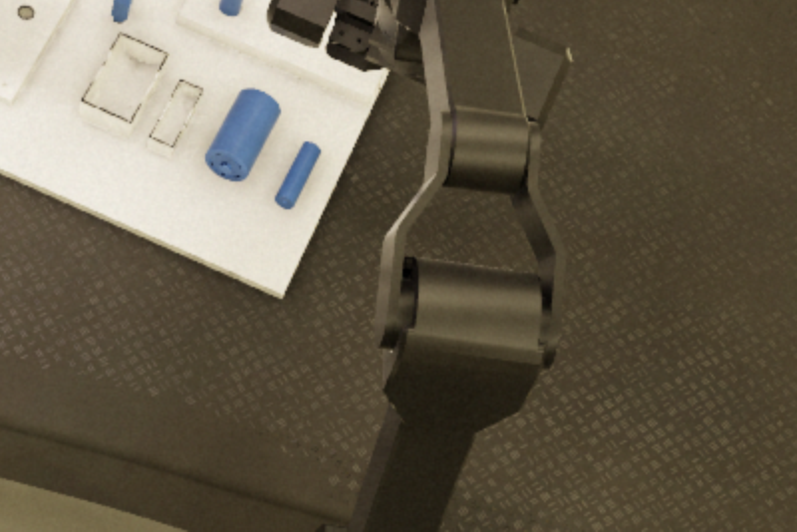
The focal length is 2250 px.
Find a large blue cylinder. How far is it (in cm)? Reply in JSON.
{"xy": [242, 126], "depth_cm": 152.8}
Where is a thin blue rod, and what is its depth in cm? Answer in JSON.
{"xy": [287, 200], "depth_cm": 152.5}
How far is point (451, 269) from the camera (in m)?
1.067
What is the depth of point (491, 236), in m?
1.554
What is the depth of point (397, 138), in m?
1.588
